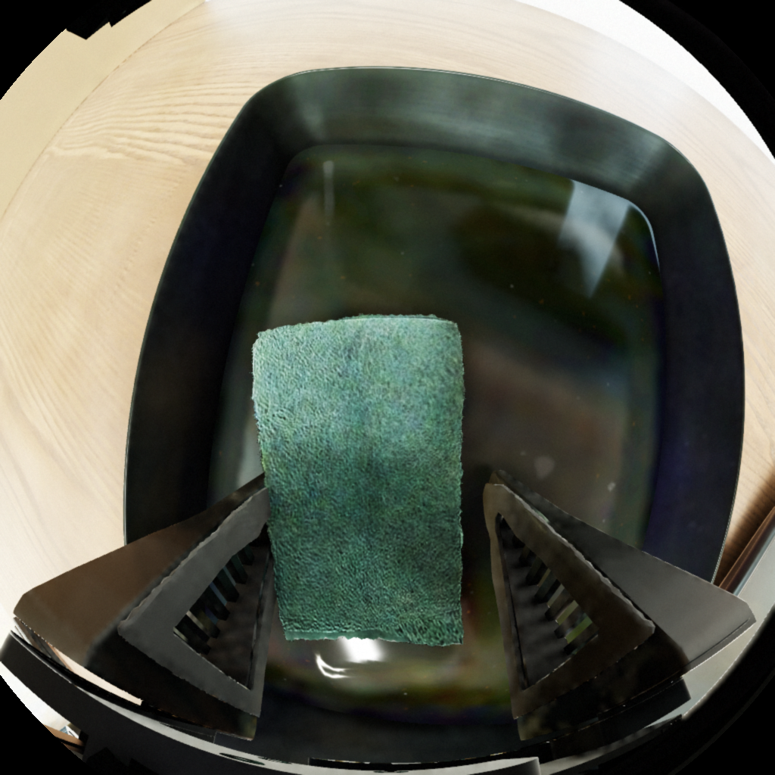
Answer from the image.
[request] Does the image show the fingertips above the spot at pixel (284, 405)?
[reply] no
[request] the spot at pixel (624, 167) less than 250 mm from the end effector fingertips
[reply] yes
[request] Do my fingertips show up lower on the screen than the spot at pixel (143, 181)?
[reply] yes
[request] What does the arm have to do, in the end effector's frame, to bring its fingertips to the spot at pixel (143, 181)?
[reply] left 151 mm, up 122 mm, forward 107 mm
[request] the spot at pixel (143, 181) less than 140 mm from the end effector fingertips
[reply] no
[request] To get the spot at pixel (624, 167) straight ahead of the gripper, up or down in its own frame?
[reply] up
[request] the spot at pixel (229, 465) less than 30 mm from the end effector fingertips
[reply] no
